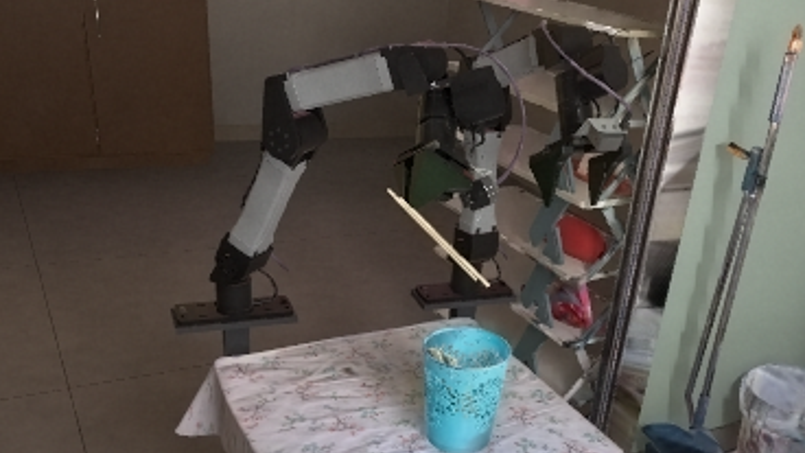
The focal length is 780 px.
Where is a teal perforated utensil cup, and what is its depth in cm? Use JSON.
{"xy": [440, 432], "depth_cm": 115.9}
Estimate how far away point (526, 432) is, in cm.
124.2
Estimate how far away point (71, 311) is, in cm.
224.9
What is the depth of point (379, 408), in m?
1.25
